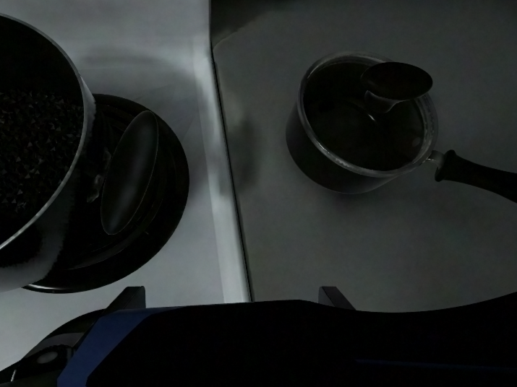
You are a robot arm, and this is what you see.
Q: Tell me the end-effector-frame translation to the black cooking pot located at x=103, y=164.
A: Using the gripper's own axes, the move from the fingertips to the black cooking pot located at x=103, y=164 is 0.102 m left, 0.059 m up and 0.100 m forward.
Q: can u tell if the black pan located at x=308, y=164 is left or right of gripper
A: To reach the black pan located at x=308, y=164, the hand has to go right.
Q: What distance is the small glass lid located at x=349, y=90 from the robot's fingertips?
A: The small glass lid located at x=349, y=90 sits 0.241 m from the gripper's fingertips.
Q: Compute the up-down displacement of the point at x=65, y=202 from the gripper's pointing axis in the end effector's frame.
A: In the wrist camera image, the vertical offset of the point at x=65, y=202 from the gripper's pointing line is 0.032 m up.
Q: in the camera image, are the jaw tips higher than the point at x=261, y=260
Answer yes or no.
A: No.
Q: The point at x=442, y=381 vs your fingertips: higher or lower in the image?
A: In the image, the point at x=442, y=381 appears lower than the fingertips.
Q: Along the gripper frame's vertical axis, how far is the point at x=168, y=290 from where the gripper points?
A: The TCP, moving up or down in the end effector's frame to center on the point at x=168, y=290, needs to go 0.071 m down.
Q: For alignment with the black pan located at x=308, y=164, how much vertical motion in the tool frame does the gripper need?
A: To bring the jaws onto the black pan located at x=308, y=164 vertically in the wrist view, the gripper should travel 0.059 m up.
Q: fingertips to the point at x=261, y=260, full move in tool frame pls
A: Using the gripper's own axes, the move from the fingertips to the point at x=261, y=260 is 0.027 m right, 0.045 m down and 0.175 m forward.
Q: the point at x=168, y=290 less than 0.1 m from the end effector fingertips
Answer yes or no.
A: no
